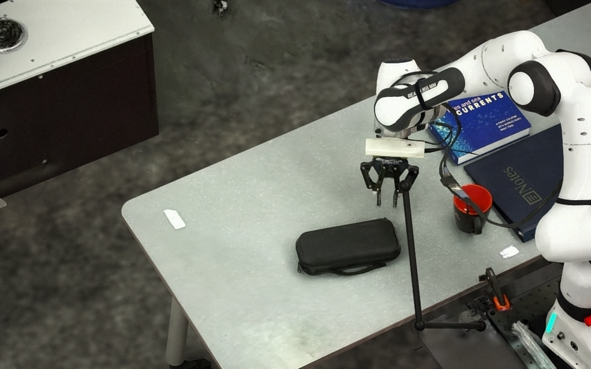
**Depth to the black zip case at pixel [324, 247], please.
1) 9.6 ft
2) 6.3 ft
3) 14.4 ft**
3)

**Work out which of the spot at pixel [351, 6] and the spot at pixel [445, 343] is closer to the camera.
1) the spot at pixel [445, 343]
2) the spot at pixel [351, 6]**
1)

**Distance of the spot at pixel [313, 144] from camera < 10 ft?
1) Yes
2) No**
2)

**Seen from the camera, which is farther off, the spot at pixel [528, 14] or the spot at pixel [480, 69]?
1) the spot at pixel [528, 14]
2) the spot at pixel [480, 69]**
1)

**From where this photo was taken, how far away is the spot at pixel [15, 214]?
1) 38.4 ft
2) 8.4 ft
3) 82.0 ft
4) 18.0 ft**
4)

**Checking: how far is the spot at pixel [331, 32] from my camera right now?
1) 19.5 ft
2) 36.6 ft**
1)

